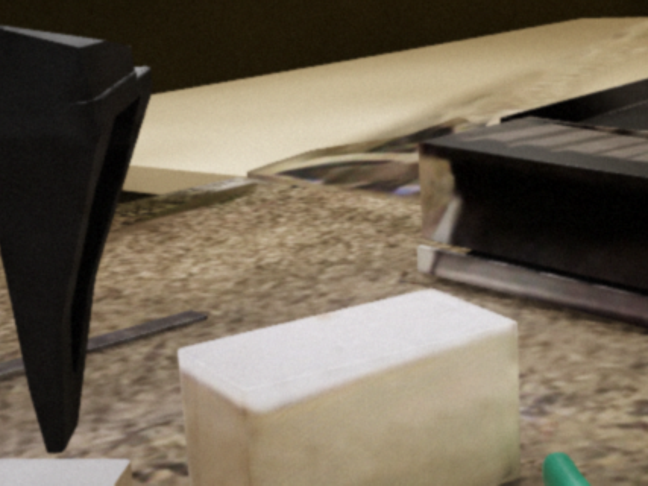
The dark ribbed box at (531, 166) appears at a camera distance of 0.616 m.
The Euclidean distance from the long grey metal strip at (163, 327) to the dark ribbed box at (531, 166) measures 0.198 m.
Point (413, 445) and point (627, 196) sit about 0.237 m from each other.
The estimated depth of the long grey metal strip at (163, 327) from the camera is 0.600 m.
From the viewpoint of this photo, point (413, 445) is 0.390 m away.
The camera's distance to point (337, 404) comes out to 0.372 m.
Point (465, 421) appears at a camera distance of 0.398 m.
Of the pair point (25, 304) and point (452, 347), the one farther out is point (452, 347).
